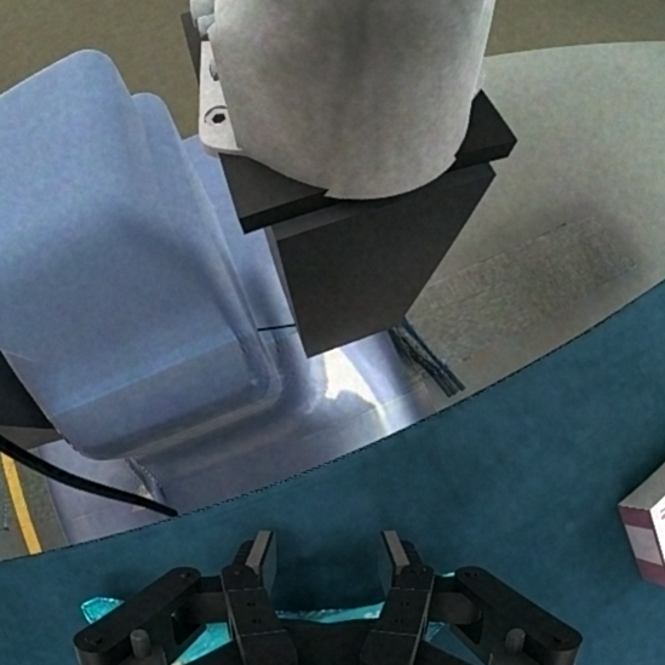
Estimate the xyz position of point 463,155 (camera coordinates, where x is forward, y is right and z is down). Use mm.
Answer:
(217, 75, -100)

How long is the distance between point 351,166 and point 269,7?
0.087 meters

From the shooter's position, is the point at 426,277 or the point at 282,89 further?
the point at 426,277

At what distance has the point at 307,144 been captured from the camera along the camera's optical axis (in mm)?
185

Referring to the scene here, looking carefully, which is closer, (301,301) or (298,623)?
(298,623)

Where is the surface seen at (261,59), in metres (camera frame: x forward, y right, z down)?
(0.145, -0.029, -0.111)

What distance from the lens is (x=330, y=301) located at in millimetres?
365

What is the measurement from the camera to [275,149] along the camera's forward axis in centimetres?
19.5

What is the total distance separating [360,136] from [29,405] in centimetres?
50.8

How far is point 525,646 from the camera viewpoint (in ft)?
0.283

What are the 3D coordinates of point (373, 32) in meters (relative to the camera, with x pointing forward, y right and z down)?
(0.122, 0.015, -0.105)

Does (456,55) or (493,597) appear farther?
(456,55)

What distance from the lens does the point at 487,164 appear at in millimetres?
234

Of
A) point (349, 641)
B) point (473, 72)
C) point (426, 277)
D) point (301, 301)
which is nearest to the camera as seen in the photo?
point (349, 641)

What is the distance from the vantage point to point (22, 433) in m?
0.432

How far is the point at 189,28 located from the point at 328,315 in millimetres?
285

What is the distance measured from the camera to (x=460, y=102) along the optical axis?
182mm

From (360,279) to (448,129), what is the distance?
0.531 ft

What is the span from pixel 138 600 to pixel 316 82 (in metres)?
0.197

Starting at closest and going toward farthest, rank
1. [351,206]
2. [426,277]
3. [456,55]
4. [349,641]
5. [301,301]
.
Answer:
[349,641] < [456,55] < [351,206] < [301,301] < [426,277]

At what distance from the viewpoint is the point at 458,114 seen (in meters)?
0.189

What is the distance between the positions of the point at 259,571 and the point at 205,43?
1.004 feet

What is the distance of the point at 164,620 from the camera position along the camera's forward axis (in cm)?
10.1
